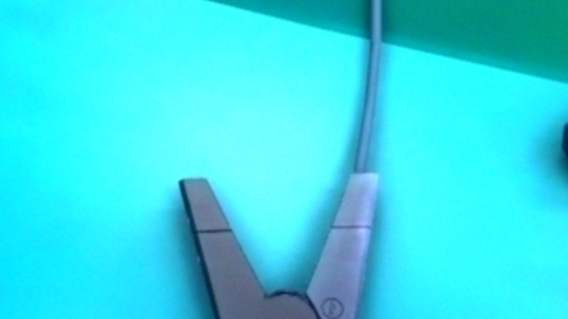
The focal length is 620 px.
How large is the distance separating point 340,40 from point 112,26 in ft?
0.426

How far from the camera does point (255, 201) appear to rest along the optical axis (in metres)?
0.290

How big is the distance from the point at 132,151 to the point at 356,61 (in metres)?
0.129

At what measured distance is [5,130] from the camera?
0.308m

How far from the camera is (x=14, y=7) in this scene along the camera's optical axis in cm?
35.7

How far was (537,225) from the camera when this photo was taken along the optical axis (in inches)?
11.35

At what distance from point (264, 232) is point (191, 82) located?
9.6 centimetres

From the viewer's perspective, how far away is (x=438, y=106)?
12.74 inches

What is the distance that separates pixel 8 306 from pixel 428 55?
24.4 cm

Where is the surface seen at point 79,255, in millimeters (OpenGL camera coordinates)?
(-92, -43, -272)

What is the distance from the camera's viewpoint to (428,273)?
0.274 m

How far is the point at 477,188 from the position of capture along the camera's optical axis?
0.298 meters

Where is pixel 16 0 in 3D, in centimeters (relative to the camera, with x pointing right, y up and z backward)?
(-16.2, 9.6, -36.0)

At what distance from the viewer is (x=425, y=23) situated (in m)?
0.356

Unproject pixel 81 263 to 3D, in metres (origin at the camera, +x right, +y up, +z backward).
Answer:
(-0.091, -0.046, -0.270)

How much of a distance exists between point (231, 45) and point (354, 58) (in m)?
0.068

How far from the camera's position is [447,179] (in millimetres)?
300
